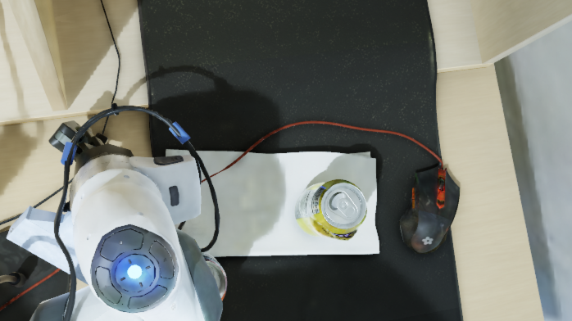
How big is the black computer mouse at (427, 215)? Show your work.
Physical span: about 12.2 cm
Edges: (416, 253), (443, 169)
Span in the image = sqrt((443 - 416)^2 + (253 - 169)^2) = 88 px
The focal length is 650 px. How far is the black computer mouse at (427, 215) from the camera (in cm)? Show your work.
Distance = focal length * physical span / span in the image = 650 * 12.2 / 88 = 90.1 cm
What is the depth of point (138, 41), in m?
0.847
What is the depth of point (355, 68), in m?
0.884
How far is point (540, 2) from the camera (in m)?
0.789
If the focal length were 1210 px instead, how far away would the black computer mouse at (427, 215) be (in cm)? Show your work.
Distance = focal length * physical span / span in the image = 1210 * 12.2 / 88 = 167.8 cm
